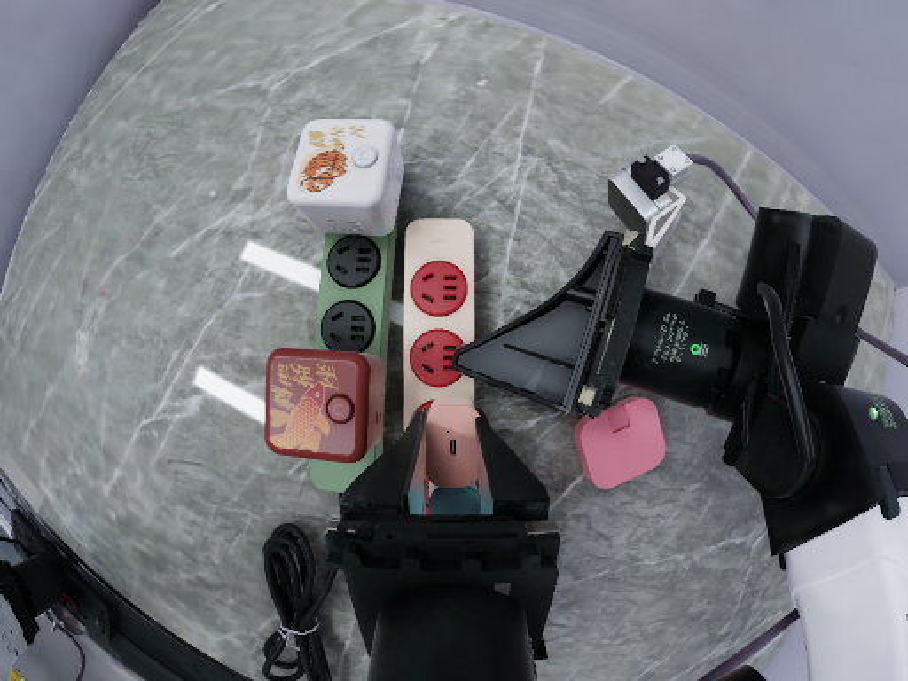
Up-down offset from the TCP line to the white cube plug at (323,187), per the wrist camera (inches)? up: 5 inches
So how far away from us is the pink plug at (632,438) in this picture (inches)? around 10 inches
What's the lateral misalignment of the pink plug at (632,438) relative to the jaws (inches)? right: 5 inches
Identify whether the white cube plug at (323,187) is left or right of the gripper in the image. left
